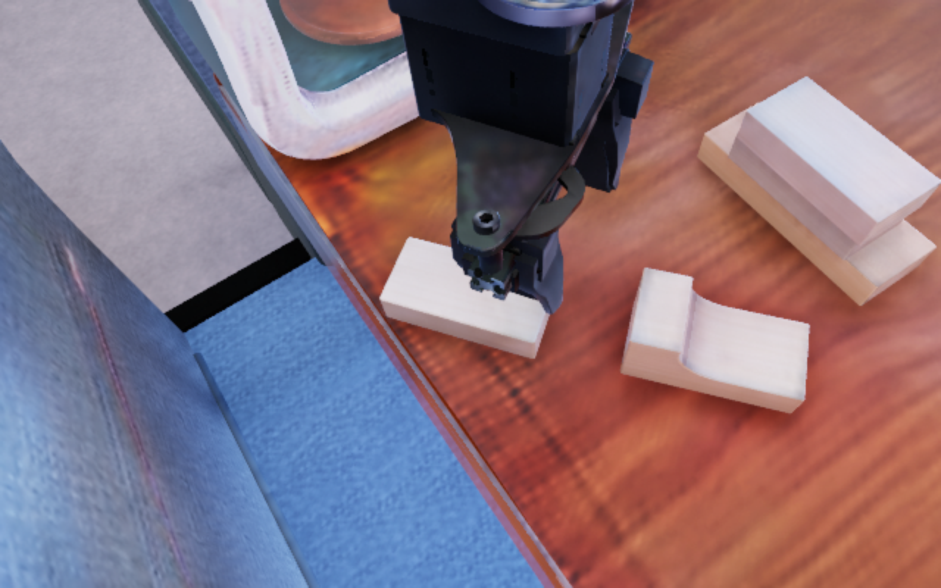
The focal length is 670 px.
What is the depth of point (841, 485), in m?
0.221
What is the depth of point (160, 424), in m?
0.395
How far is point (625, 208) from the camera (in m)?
0.281
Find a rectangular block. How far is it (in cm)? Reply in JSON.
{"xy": [797, 147], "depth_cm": 23.4}
